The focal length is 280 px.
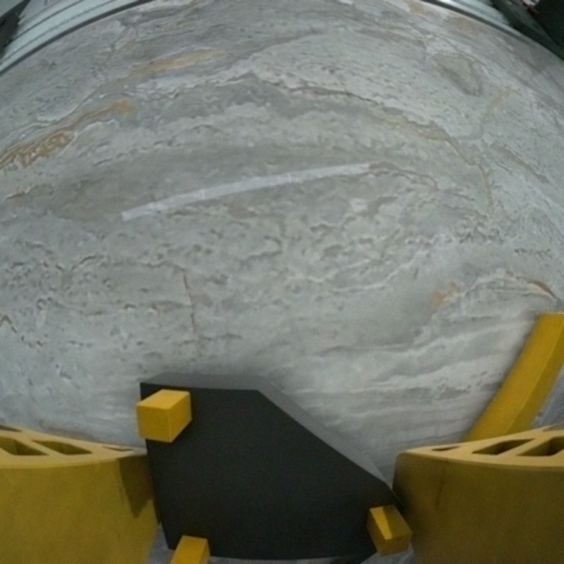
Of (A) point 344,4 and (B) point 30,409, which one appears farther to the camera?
(A) point 344,4

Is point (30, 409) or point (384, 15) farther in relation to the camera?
point (384, 15)

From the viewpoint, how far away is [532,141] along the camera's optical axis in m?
0.091

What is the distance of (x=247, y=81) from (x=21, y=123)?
0.344ft

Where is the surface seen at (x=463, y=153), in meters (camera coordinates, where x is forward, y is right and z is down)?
(0.084, 0.070, -0.050)

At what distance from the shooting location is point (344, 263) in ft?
0.250

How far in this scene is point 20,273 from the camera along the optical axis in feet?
0.221

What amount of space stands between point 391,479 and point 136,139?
0.460ft

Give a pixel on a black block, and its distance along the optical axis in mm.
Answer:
[214, 501], 44 mm

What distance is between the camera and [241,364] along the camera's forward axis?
72mm

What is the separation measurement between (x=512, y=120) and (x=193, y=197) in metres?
0.154

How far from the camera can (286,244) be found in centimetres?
7.5

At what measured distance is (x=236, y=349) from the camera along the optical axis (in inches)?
2.83

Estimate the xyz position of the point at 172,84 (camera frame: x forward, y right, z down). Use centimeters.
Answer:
(7.7, -3.9, -7.0)

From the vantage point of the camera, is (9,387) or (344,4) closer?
(9,387)

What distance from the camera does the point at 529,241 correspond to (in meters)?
0.084

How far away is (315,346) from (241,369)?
0.021 m

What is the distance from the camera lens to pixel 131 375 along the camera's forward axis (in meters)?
0.069
